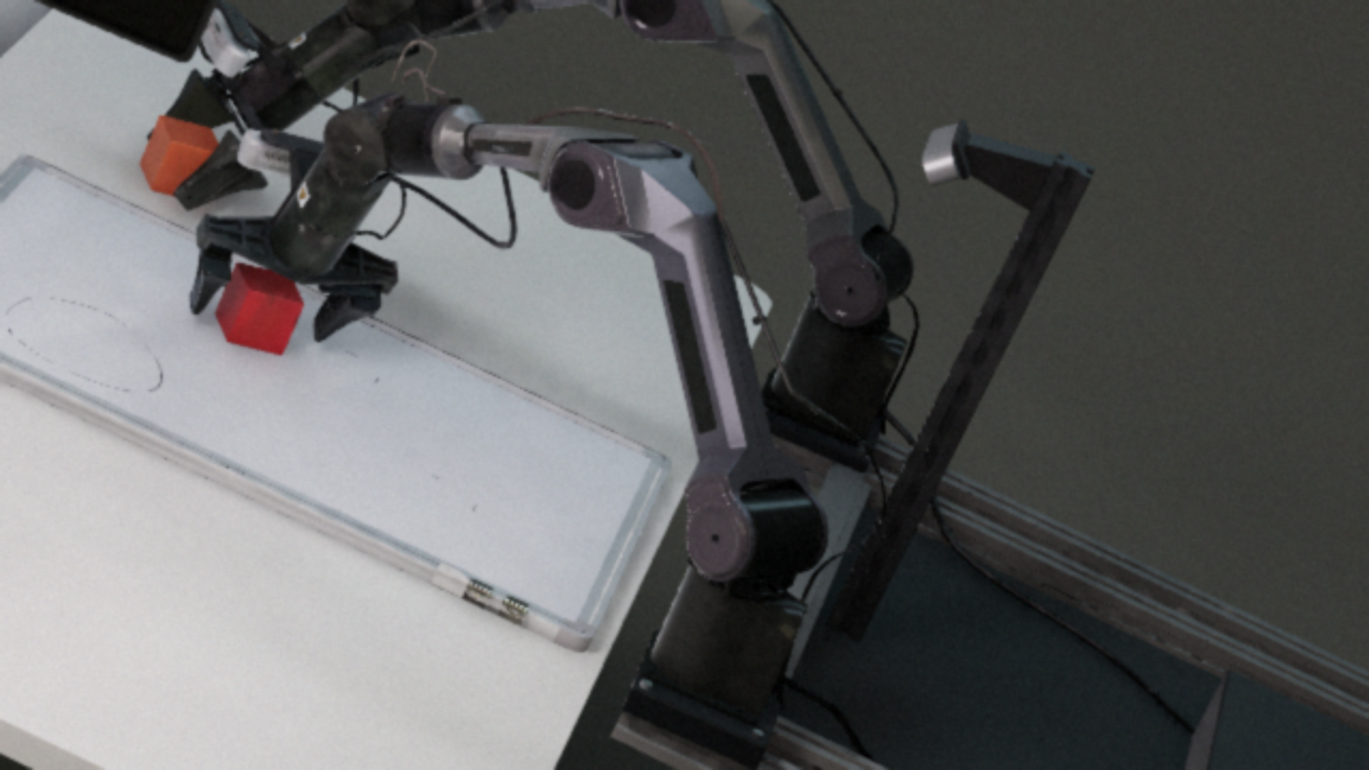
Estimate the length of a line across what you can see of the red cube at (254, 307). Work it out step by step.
Physical size ≈ 6.5 cm
Edge pixels: (222, 294), (295, 325)
Size in pixels = √((295 − 222)² + (325 − 294)²) = 79 px
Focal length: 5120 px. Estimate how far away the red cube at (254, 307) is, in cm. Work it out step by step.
Depth = focal length × physical size / size in pixels = 5120 × 6.5 / 79 = 421.3 cm
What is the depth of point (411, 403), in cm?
412.3
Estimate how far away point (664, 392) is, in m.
4.41
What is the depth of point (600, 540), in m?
4.05
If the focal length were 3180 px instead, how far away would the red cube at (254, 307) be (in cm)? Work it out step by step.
Depth = focal length × physical size / size in pixels = 3180 × 6.5 / 79 = 261.6 cm
